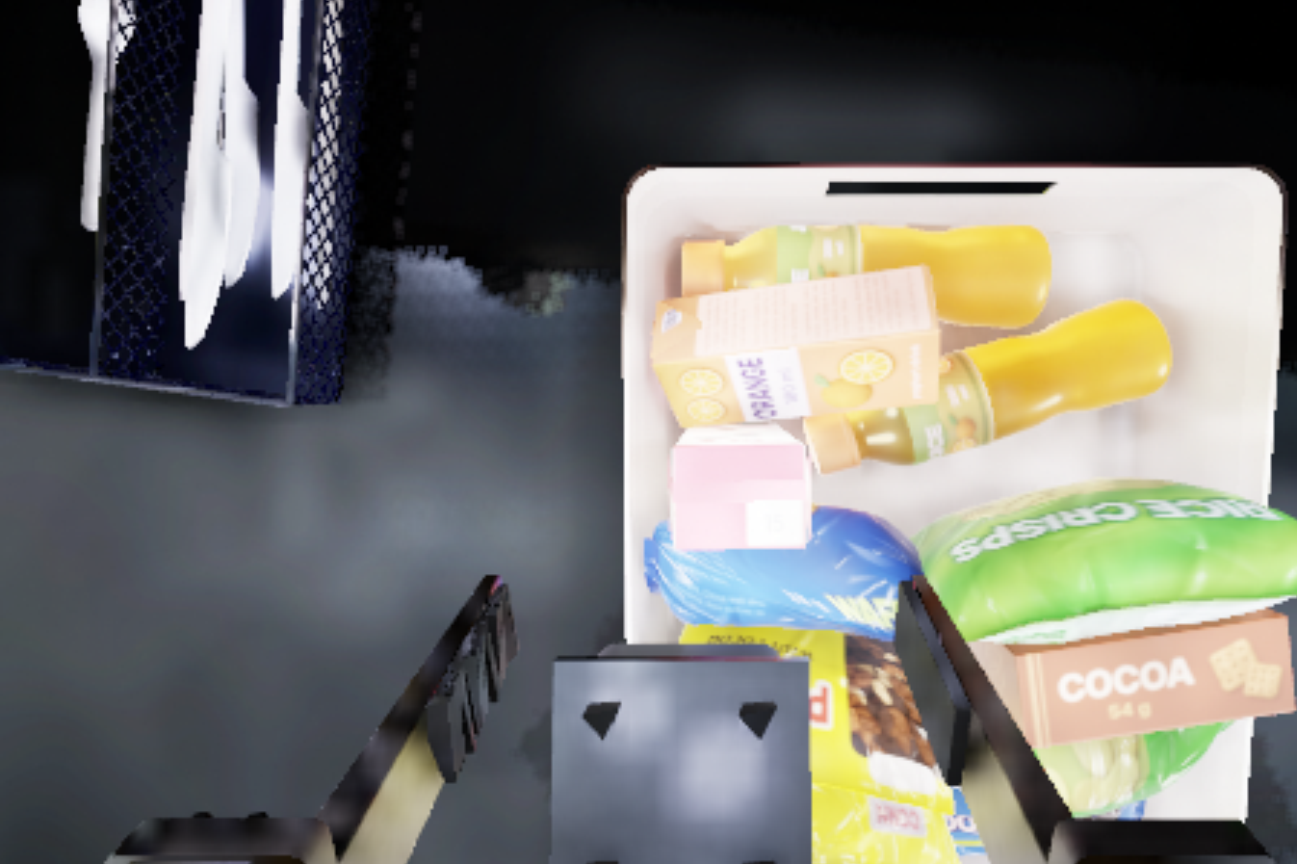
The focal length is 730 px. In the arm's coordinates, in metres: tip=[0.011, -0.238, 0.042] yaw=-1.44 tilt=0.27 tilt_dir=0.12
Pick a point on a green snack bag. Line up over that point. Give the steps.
Green snack bag: pixel (1009, 579)
Spot straight below the gripper: (709, 549)
Gap right in the picture ≈ 0.102 m
Gap up in the picture ≈ -0.008 m
Picture right, in the arm's axes = (cos(yaw), sin(yaw)) = (cos(-1.44), sin(-1.44)) = (0.130, -0.991)
Picture up, in the arm's axes = (-sin(yaw), cos(yaw)) = (0.991, 0.130)
Move = gap right × picture right + gap up × picture up = 0.102 × (0.130, -0.991) + (-0.008) × (0.991, 0.130) = (0.005, -0.102) m
Target = tip + move = (0.011, -0.238) + (0.005, -0.102) = (0.016, -0.340) m
Distance to move = √(0.005² + (-0.102)²) = 0.102 m
Lined up before moving (within 0.02 m)? 0.102 ≥ 0.02, so no
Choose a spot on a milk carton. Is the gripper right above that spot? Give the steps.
Milk carton: pixel (761, 504)
Spot straight below the gripper: (709, 549)
Gap right in the picture ≈ 0.017 m
Gap up in the picture ≈ 0.017 m
Picture right, in the arm's axes = (cos(yaw), sin(yaw)) = (cos(-1.44), sin(-1.44)) = (0.130, -0.991)
Picture up, in the arm's axes = (-sin(yaw), cos(yaw)) = (0.991, 0.130)
Move = gap right × picture right + gap up × picture up = 0.017 × (0.130, -0.991) + 0.017 × (0.991, 0.130) = (0.019, -0.015) m
Target = tip + move = (0.011, -0.238) + (0.019, -0.015) = (0.030, -0.253) m
Distance to move = √(0.019² + (-0.015)²) = 0.024 m
Lined up (within 0.02 m)? 0.024 ≥ 0.02, so no
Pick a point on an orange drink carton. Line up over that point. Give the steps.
Orange drink carton: pixel (766, 362)
Spot straight below the gripper: (709, 549)
Gap right in the picture ≈ 0.023 m
Gap up in the picture ≈ 0.067 m
Picture right, in the arm's axes = (cos(yaw), sin(yaw)) = (cos(-1.44), sin(-1.44)) = (0.130, -0.991)
Picture up, in the arm's axes = (-sin(yaw), cos(yaw)) = (0.991, 0.130)
Move = gap right × picture right + gap up × picture up = 0.023 × (0.130, -0.991) + 0.067 × (0.991, 0.130) = (0.069, -0.014) m
Target = tip + move = (0.011, -0.238) + (0.069, -0.014) = (0.080, -0.252) m
Distance to move = √(0.069² + (-0.014)²) = 0.070 m
Lined up before moving (within 0.02 m)? 0.070 ≥ 0.02, so no
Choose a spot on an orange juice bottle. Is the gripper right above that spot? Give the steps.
Orange juice bottle: pixel (1012, 388)
Spot straight below the gripper: (709, 549)
Gap right in the picture ≈ 0.133 m
Gap up in the picture ≈ 0.056 m
Picture right, in the arm's axes = (cos(yaw), sin(yaw)) = (cos(-1.44), sin(-1.44)) = (0.130, -0.991)
Picture up, in the arm's axes = (-sin(yaw), cos(yaw)) = (0.991, 0.130)
Move = gap right × picture right + gap up × picture up = 0.133 × (0.130, -0.991) + 0.056 × (0.991, 0.130) = (0.073, -0.125) m
Target = tip + move = (0.011, -0.238) + (0.073, -0.125) = (0.084, -0.363) m
Distance to move = √(0.073² + (-0.125)²) = 0.145 m
Lined up (within 0.02 m)? 0.145 ≥ 0.02, so no
